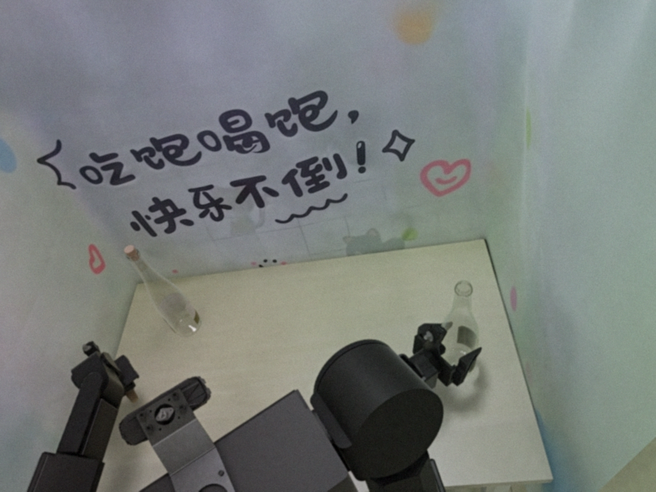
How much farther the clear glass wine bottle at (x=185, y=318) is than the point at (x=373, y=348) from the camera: 62.8 centimeters.
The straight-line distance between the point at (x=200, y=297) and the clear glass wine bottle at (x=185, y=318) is 13.8 centimeters.
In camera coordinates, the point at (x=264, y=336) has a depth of 121.7 centimeters.
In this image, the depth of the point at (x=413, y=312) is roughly 118.6 centimeters.
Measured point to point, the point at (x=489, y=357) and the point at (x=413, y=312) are 20.5 centimeters apart.
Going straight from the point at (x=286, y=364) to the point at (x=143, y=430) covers 67.9 centimeters.
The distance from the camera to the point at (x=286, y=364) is 115.7 centimeters.
